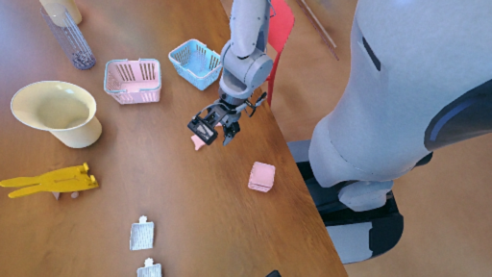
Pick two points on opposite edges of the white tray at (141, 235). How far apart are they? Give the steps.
True span: about 5.5 cm
Opposite edges: (130, 232), (153, 232)
Apparent span = 153 - 130 = 23 px
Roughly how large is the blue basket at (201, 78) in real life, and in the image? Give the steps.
True span: about 16.9 cm
Opposite edges: (176, 47), (217, 77)
Apparent span = sqrt((217 - 176)^2 + (77 - 47)^2) = 51 px
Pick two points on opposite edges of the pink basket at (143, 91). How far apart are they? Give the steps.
True span: about 13.4 cm
Opposite edges: (132, 60), (132, 102)
Apparent span = 102 - 60 = 42 px
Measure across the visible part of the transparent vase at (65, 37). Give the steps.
True span: about 7.0 cm
Opposite edges: (58, 42), (78, 29)
Apparent span = sqrt((78 - 58)^2 + (42 - 29)^2) = 24 px
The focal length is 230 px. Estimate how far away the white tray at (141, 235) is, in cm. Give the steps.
Distance = focal length * true span / apparent span = 230 * 5.5 / 23 = 55.0 cm
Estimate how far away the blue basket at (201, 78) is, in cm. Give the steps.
Distance = focal length * true span / apparent span = 230 * 16.9 / 51 = 76.2 cm
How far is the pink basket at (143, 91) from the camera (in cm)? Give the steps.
Distance = focal length * true span / apparent span = 230 * 13.4 / 42 = 73.4 cm
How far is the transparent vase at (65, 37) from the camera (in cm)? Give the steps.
Distance = focal length * true span / apparent span = 230 * 7.0 / 24 = 67.1 cm
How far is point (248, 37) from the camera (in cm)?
46.4
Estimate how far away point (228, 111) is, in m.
0.54
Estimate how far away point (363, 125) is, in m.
0.45
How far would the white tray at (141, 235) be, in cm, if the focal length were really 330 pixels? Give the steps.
Distance = focal length * true span / apparent span = 330 * 5.5 / 23 = 78.9 cm
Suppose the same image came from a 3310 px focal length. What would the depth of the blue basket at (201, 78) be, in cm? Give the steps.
Distance = focal length * true span / apparent span = 3310 * 16.9 / 51 = 1096.8 cm
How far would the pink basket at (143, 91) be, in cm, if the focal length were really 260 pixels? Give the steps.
Distance = focal length * true span / apparent span = 260 * 13.4 / 42 = 83.0 cm
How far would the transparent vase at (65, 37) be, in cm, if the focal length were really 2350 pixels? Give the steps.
Distance = focal length * true span / apparent span = 2350 * 7.0 / 24 = 685.4 cm
